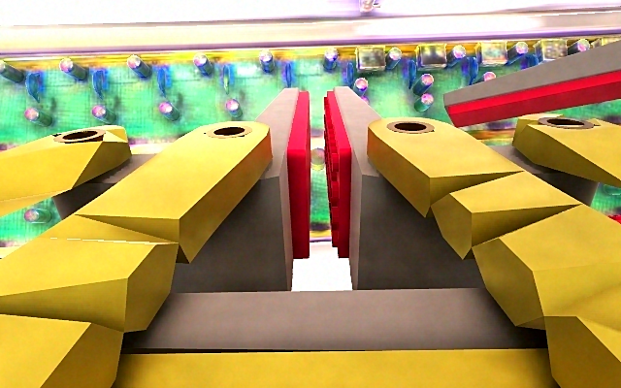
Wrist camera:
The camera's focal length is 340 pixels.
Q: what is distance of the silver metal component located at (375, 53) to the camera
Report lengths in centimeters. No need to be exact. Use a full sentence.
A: From the lens, the silver metal component located at (375, 53) is about 16 cm away.
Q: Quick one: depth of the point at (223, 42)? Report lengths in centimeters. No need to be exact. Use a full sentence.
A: The camera depth at the point at (223, 42) is 17 cm.
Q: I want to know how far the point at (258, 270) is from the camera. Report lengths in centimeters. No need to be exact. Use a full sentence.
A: The distance from the camera to the point at (258, 270) is 5 cm.
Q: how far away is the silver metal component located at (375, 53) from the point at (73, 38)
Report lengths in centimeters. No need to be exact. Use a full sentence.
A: Measured point to point, the point at (73, 38) and the silver metal component located at (375, 53) are 15 cm apart.
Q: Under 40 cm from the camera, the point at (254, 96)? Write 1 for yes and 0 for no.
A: 1
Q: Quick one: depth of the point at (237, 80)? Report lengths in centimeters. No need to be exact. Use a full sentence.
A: Along the camera's viewing axis, the point at (237, 80) is 17 cm out.
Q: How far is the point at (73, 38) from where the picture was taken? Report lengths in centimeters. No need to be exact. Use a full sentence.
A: The point at (73, 38) lies at roughly 17 cm from the camera.
